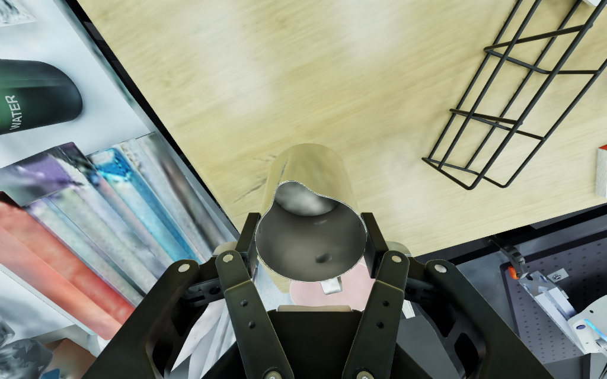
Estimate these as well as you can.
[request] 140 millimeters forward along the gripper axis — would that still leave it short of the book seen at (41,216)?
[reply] No
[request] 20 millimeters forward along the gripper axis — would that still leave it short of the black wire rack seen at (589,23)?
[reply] Yes
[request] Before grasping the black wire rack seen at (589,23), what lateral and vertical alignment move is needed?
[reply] Right 188 millimeters; up 122 millimeters
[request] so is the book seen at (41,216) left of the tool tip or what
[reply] Yes
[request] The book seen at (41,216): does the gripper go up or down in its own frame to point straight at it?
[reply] Down
